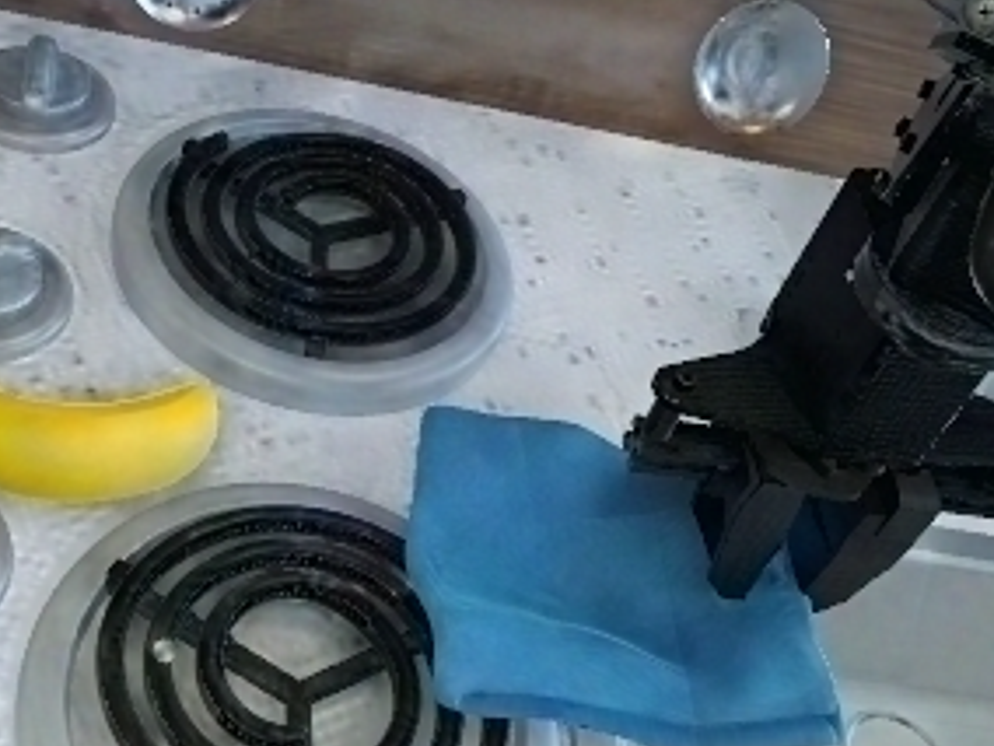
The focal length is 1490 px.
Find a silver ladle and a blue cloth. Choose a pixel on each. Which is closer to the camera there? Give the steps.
Silver ladle: pixel (754, 85), depth ≈ 55.7 cm
Blue cloth: pixel (547, 516), depth ≈ 40.4 cm
Depths: 40.4 < 55.7
Answer: blue cloth
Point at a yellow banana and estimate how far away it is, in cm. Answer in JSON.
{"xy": [166, 446], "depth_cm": 39.3}
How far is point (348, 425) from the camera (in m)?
0.445
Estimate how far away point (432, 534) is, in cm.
39.0
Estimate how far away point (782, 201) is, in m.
0.584
